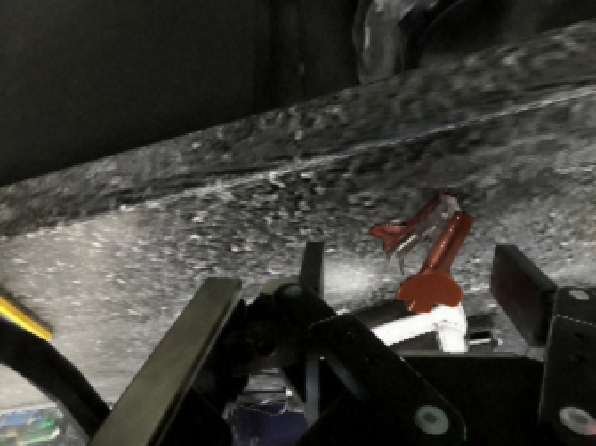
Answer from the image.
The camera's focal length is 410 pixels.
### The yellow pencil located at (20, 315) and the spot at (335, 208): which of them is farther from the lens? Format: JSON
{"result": "yellow pencil located at (20, 315)"}

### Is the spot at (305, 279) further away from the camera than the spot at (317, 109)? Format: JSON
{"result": false}

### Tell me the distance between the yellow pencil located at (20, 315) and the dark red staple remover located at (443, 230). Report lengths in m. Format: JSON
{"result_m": 0.266}

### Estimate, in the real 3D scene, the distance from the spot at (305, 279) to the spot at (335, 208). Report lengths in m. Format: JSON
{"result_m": 0.072}

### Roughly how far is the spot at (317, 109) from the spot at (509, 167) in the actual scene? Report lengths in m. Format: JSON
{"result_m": 0.089}

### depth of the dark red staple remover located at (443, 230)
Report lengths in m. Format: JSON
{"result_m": 0.178}

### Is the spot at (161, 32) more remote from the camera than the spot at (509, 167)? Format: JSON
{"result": true}

